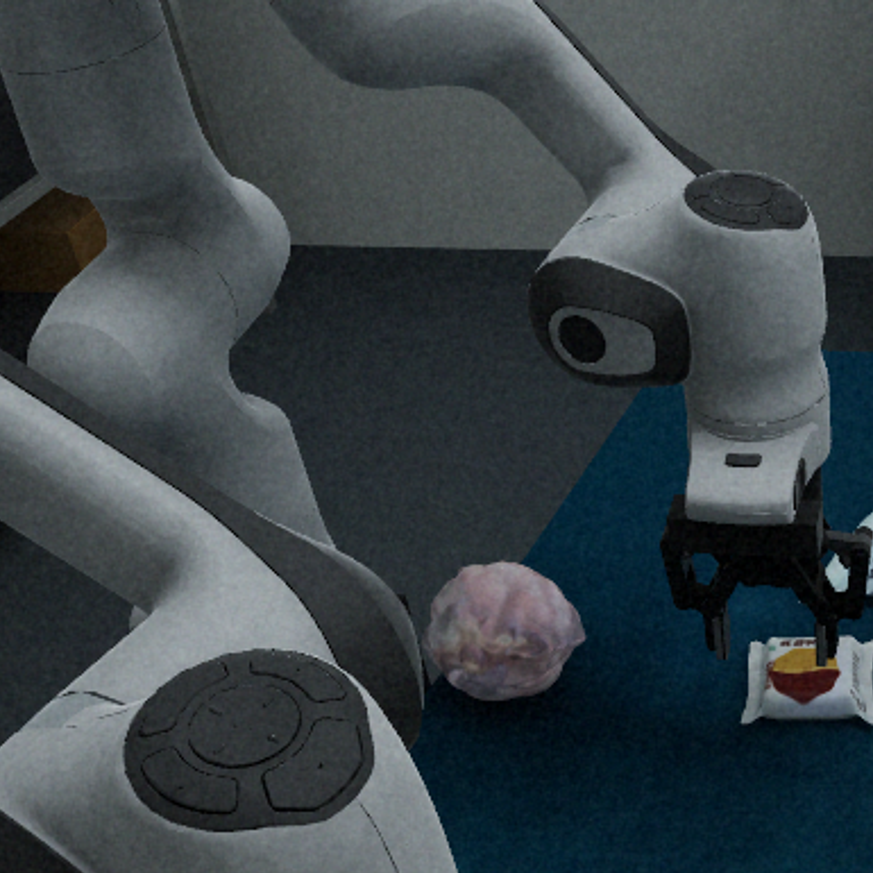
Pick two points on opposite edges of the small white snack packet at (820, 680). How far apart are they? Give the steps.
Physical span ≈ 9.1 cm
Endpoints: (748, 679), (872, 681)
Span in pixels = √((872 - 748)² + (681 - 679)²) = 124 px
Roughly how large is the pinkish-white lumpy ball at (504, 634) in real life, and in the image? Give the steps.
Physical span ≈ 11.2 cm
Endpoints: (440, 589), (560, 674)
Span in pixels = √((560 - 440)² + (674 - 589)²) = 147 px
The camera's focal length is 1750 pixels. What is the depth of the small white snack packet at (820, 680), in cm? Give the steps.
Distance = focal length × physical span / span in pixels = 1750 × 9.1 / 124 = 128.4 cm
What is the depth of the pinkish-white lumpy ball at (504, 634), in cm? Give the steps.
Distance = focal length × physical span / span in pixels = 1750 × 11.2 / 147 = 133.3 cm
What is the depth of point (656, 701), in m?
1.323
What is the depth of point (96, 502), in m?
0.619
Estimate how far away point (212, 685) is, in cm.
50.7
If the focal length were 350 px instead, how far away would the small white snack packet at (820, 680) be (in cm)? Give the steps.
Distance = focal length × physical span / span in pixels = 350 × 9.1 / 124 = 25.7 cm
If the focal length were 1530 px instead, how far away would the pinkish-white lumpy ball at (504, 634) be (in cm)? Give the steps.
Distance = focal length × physical span / span in pixels = 1530 × 11.2 / 147 = 116.6 cm
